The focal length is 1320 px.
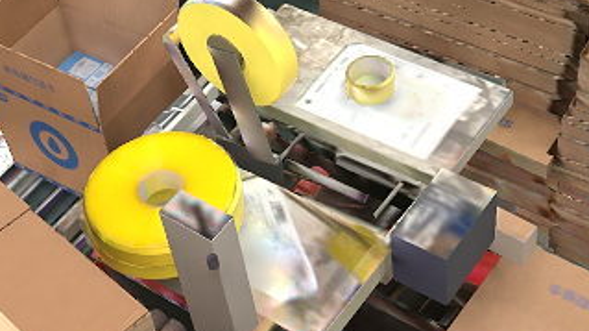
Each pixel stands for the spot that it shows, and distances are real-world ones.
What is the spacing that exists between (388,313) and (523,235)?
59.2 cm

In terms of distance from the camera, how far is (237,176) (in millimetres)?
2388

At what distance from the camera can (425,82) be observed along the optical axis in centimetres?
263.1

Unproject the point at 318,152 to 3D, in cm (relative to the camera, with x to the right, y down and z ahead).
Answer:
(4.6, -2.5, 257.9)

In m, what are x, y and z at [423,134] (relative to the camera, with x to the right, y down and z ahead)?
(0.246, -0.060, 2.540)

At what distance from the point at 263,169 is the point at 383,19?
693mm

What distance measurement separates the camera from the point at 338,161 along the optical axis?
8.413ft

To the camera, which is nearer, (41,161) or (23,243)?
(23,243)

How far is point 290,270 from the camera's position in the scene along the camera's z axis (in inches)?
92.77

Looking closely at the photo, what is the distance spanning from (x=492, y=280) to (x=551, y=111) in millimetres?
643

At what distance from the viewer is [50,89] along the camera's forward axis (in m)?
2.855

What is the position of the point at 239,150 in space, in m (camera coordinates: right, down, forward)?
(-0.108, -0.029, 2.573)

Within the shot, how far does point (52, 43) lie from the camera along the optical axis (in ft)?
10.478

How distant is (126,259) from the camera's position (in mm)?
2329

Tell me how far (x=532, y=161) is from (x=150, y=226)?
3.326 feet

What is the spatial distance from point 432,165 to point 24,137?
1.089m

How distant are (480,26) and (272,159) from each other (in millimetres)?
701

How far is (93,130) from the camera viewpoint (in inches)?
112.85

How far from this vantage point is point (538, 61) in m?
2.932
